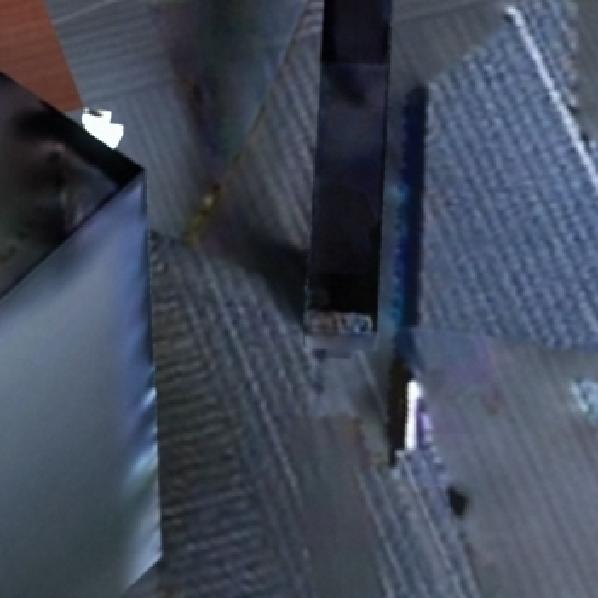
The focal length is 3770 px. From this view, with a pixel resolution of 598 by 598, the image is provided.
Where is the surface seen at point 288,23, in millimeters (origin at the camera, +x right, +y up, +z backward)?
(-9, 234, -3199)

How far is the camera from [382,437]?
116.12 inches

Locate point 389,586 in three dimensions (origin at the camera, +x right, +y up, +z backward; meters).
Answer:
(0.068, -0.219, -2.868)

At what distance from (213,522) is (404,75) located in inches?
18.56

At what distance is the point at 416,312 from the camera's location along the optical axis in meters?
3.021

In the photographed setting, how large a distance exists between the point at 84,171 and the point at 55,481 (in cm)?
26.5

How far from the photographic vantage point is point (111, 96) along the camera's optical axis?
3.151 metres

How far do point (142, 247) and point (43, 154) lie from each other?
10.3 centimetres

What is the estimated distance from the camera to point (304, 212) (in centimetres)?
308.0

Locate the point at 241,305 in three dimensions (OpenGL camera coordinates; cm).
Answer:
(-4.6, -0.5, -302.3)

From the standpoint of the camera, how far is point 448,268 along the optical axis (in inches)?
119.96

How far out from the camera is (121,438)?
2700 millimetres

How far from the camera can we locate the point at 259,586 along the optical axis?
2867mm

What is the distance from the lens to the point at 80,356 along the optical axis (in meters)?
2.570

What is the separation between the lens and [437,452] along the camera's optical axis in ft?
9.650
